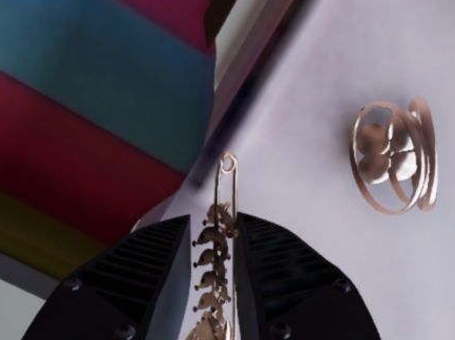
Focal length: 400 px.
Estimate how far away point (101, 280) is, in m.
0.094
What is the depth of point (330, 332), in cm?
7.5
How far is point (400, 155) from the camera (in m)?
0.160
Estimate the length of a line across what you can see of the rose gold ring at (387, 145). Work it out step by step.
Real size ≈ 4.0 cm
Edges: (386, 102), (401, 214)
Size in pixels = √((401 - 386)² + (214 - 102)²) = 113 px
